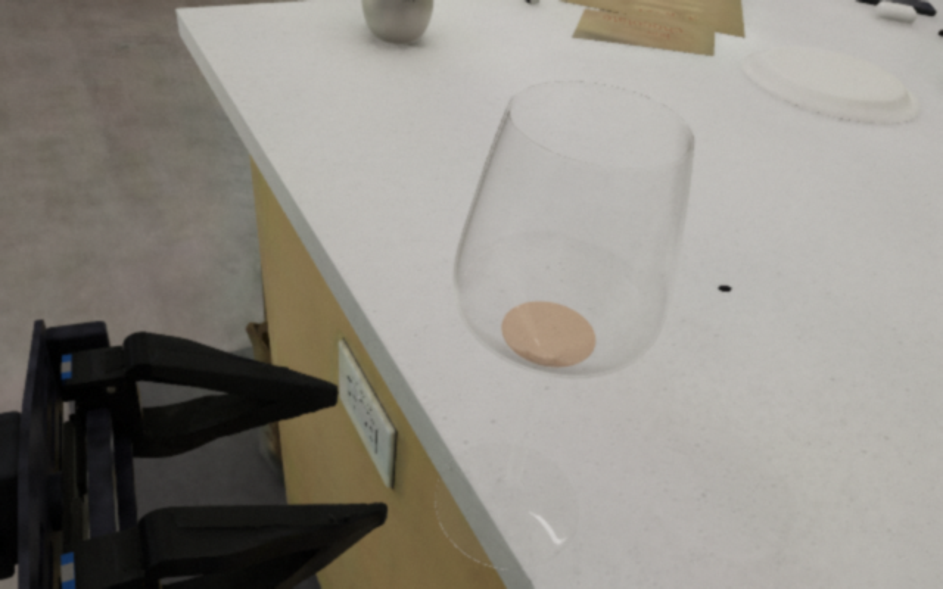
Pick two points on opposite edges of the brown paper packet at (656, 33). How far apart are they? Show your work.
Real size ~ 19.3 cm
Endpoints: (579, 23), (714, 41)
Size in pixels = sqrt((714 - 579)**2 + (41 - 23)**2) = 136 px
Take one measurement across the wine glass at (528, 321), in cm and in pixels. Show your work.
Real size ~ 7.4 cm
Endpoints: (455, 305), (651, 348)
Size in pixels = sqrt((651 - 455)**2 + (348 - 305)**2) = 201 px
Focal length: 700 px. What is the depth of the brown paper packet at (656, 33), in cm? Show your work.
Distance from the camera = focal length * real size / size in pixels = 700 * 19.3 / 136 = 99.3 cm
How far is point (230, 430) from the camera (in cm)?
30.4
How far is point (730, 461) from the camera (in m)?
0.415
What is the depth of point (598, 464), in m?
0.403
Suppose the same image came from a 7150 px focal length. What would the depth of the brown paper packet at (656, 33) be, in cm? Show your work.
Distance from the camera = focal length * real size / size in pixels = 7150 * 19.3 / 136 = 1014.7 cm
